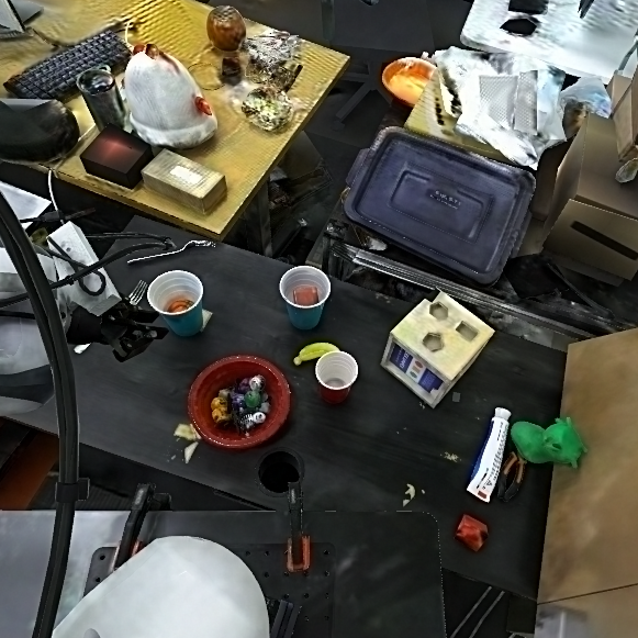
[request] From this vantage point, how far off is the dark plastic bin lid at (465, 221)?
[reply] From the lens, the dark plastic bin lid at (465, 221) is about 1068 mm away.
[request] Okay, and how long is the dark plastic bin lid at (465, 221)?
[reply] End to end, the dark plastic bin lid at (465, 221) spans about 396 mm.
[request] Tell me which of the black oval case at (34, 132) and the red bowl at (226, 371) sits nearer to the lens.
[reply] Of the black oval case at (34, 132) and the red bowl at (226, 371), the camera is closer to the red bowl.
